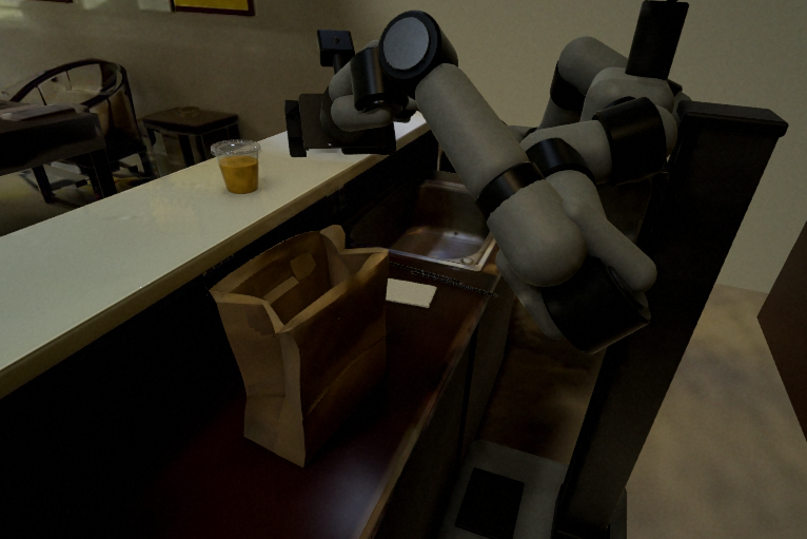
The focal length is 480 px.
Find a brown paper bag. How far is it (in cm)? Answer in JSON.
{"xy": [320, 353], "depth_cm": 61.2}
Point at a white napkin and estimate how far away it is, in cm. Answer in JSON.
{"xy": [422, 296], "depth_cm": 106.1}
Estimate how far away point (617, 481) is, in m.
1.057
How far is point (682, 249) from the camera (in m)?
0.763
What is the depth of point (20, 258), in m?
0.665
